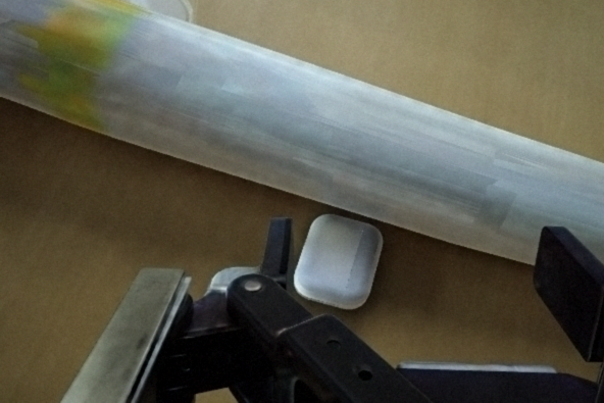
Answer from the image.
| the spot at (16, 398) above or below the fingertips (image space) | below |
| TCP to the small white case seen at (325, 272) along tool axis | 3.9 in |
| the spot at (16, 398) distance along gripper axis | 2.2 in |
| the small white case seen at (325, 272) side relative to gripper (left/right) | left |
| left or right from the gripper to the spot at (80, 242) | left |
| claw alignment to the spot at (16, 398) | left by 7.1 in, down by 4.5 in |
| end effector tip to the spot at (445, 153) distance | 4.7 in |
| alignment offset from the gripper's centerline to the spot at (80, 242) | left by 6.6 in, down by 2.4 in |
